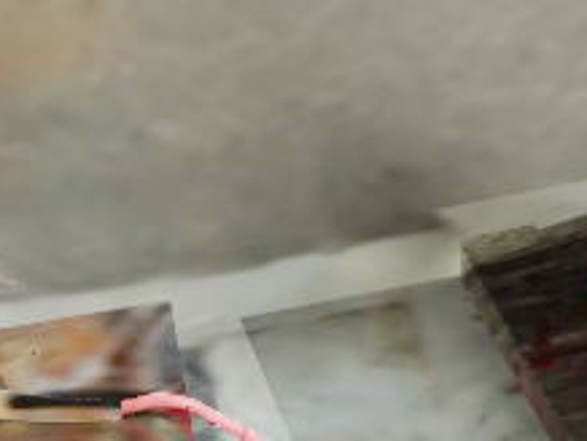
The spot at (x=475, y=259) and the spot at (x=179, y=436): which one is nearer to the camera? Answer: the spot at (x=179, y=436)
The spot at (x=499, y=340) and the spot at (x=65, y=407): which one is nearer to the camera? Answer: the spot at (x=65, y=407)
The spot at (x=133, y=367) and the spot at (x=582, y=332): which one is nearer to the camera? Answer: the spot at (x=133, y=367)
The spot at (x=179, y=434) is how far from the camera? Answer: 1005 millimeters
